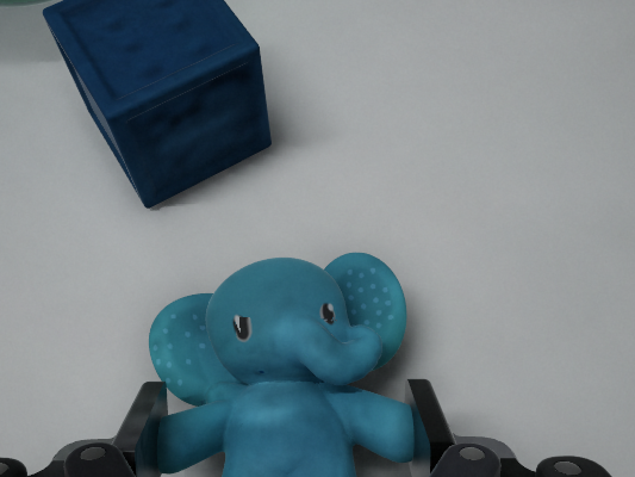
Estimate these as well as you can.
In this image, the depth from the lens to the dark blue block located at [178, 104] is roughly 230 millimeters.
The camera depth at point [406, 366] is 233 millimeters.
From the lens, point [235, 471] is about 183 millimeters away.
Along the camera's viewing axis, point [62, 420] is 226 millimeters out.
